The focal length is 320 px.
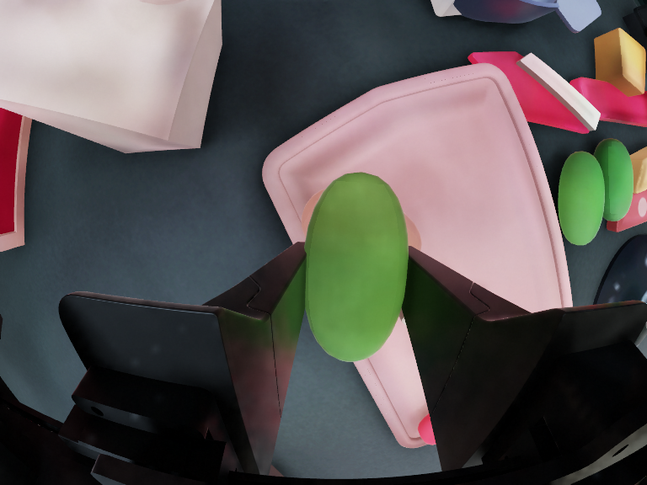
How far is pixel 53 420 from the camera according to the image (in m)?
0.038

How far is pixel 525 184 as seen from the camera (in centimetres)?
15.9

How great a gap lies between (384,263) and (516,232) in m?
0.124

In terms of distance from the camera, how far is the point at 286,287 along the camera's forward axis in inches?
2.79

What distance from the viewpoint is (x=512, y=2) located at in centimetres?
10.3

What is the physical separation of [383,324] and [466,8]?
0.165 m

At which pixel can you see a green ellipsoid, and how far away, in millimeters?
(359,291), 88 millimeters

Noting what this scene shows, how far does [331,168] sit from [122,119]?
10.2 centimetres

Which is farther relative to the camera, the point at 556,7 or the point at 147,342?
the point at 556,7

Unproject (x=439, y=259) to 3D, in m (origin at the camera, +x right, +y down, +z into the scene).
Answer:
(0.063, 0.009, 0.167)

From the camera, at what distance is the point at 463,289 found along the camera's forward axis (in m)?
0.071

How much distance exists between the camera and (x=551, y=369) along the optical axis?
0.039m

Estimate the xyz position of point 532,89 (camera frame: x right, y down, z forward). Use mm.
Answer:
(127, -93, 150)

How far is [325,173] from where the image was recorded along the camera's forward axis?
0.158 m

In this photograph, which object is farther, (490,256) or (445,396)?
(490,256)

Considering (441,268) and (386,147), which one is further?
(386,147)

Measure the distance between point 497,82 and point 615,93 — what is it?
0.112 metres

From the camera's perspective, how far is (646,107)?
141mm
